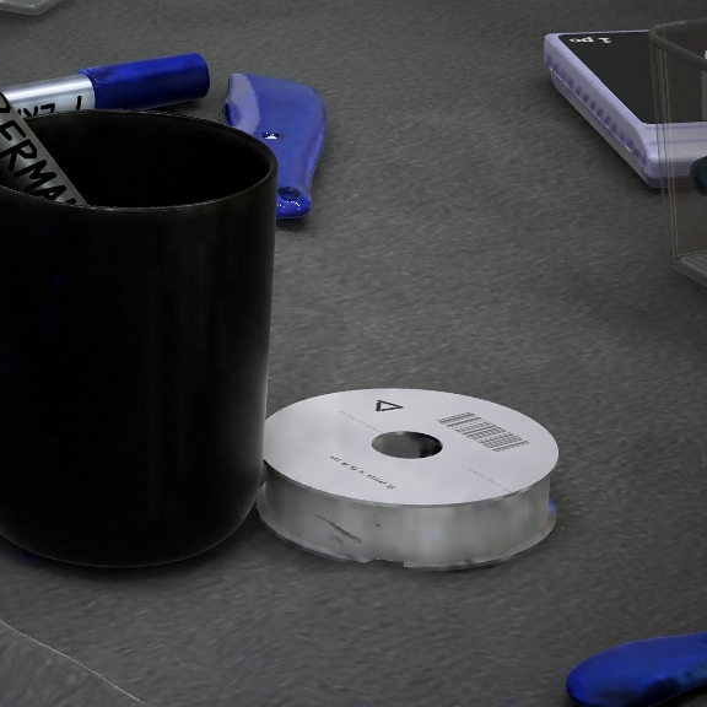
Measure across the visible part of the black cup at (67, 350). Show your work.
Real size ≈ 12.5 cm
Edge pixels: (57, 559), (79, 109)
Size in the image = √((79 - 57)² + (559 - 109)²) = 451 px
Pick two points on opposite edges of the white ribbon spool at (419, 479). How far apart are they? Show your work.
Real size ≈ 7.7 cm
Edge pixels: (265, 463), (548, 493)
Size in the image = √((548 - 265)² + (493 - 463)²) = 285 px
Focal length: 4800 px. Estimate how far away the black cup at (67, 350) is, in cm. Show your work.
Distance = focal length × real size / size in the image = 4800 × 12.5 / 451 = 133.0 cm
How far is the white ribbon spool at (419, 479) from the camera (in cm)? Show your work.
Distance = focal length × real size / size in the image = 4800 × 7.7 / 285 = 129.7 cm
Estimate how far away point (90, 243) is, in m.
1.230
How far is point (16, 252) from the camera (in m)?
1.240
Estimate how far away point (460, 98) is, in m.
1.656
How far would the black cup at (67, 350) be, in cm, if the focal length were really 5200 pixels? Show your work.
Distance = focal length × real size / size in the image = 5200 × 12.5 / 451 = 144.1 cm
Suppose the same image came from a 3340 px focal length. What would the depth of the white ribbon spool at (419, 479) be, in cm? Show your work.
Distance = focal length × real size / size in the image = 3340 × 7.7 / 285 = 90.2 cm
